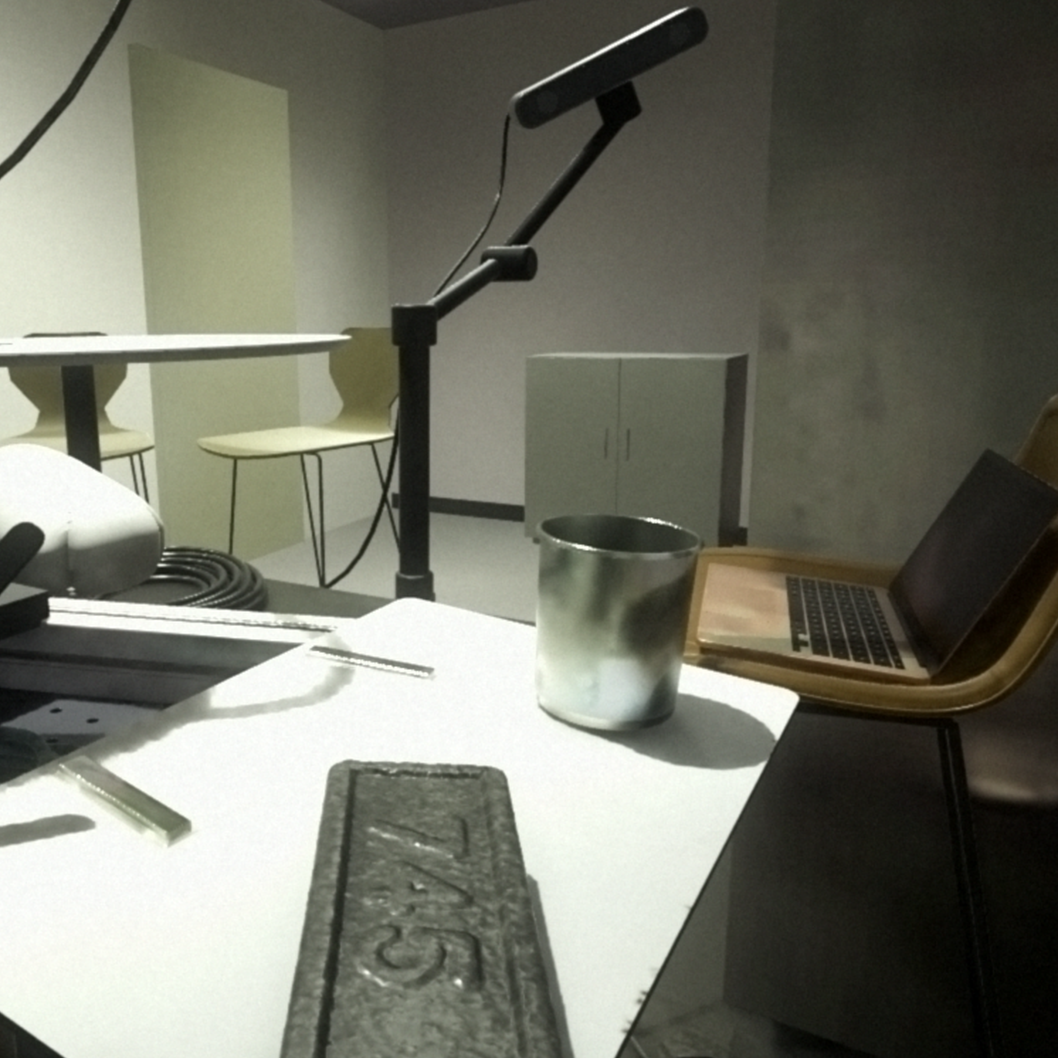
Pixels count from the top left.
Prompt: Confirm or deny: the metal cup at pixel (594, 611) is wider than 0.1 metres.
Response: No

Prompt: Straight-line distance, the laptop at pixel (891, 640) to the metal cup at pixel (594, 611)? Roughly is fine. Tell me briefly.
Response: approx 0.78 metres

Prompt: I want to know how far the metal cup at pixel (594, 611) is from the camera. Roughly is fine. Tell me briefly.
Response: Estimated at 0.33 metres.

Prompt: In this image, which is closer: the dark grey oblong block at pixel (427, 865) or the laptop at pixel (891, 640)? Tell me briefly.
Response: the dark grey oblong block

